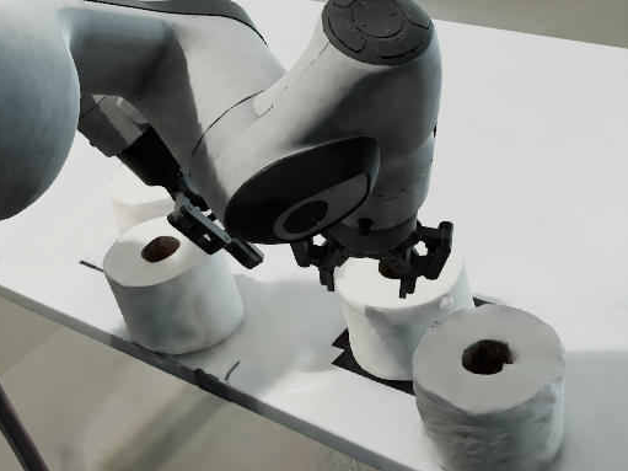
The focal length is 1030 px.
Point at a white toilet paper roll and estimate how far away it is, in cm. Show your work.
Location: (156, 263)
Opposite edges: (146, 221), (200, 349)
Size in the image = √((200 − 146)² + (349 − 221)²) = 139 px
Real size ≈ 15.6 cm
Distance from the camera = focal length × real size / size in the image = 1030 × 15.6 / 139 = 115.6 cm
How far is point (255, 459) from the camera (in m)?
2.019
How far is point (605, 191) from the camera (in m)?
1.207
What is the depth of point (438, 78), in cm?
65.7
